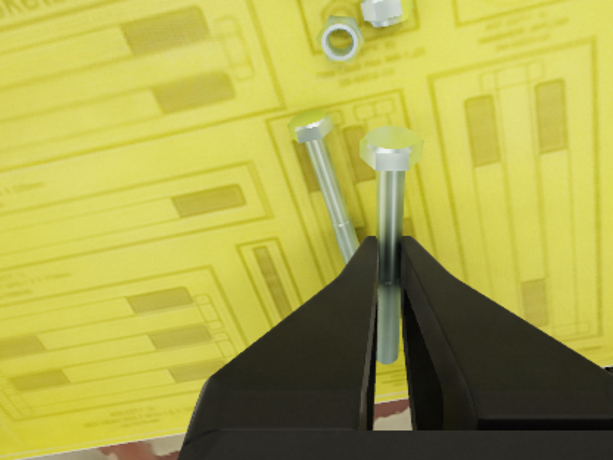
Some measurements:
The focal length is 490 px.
Prompt: How wide must the gripper open to fit around the nut near [347, 56]? (Unit: metres)
Response: 0.013

Prompt: How far into the scene is the silver nut near [391, 8], counting from the camera? (Unit: metres)
Response: 0.138

